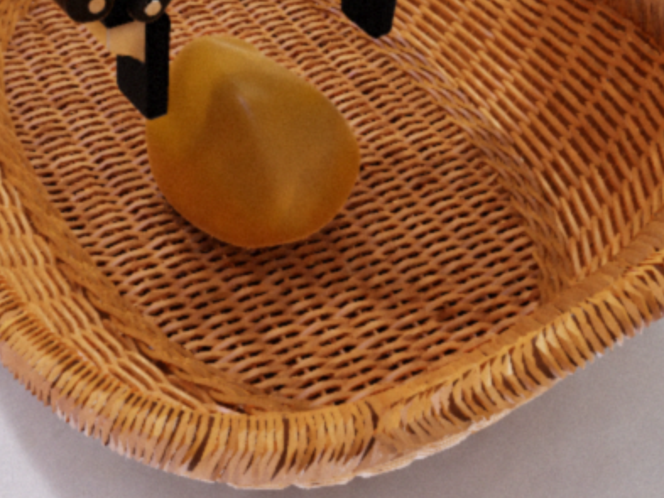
How far is the brown yellow mango at (247, 113) located from the point at (80, 360)? Give it in inches. Digits only. -> 4.6
Depth to the brown yellow mango at (247, 113), please. Give it in inches. Digits only. -> 15.4
Work out how far the point at (539, 7) is from the camera's viewpoint. Give it in inches. Digits only. -> 18.9
For this image, determine the depth of the point at (80, 360). Give it in inches. Digits only. -> 12.1
Is the distance from the camera to the point at (272, 269) smaller than the distance from the camera to the point at (289, 480)? -> No.
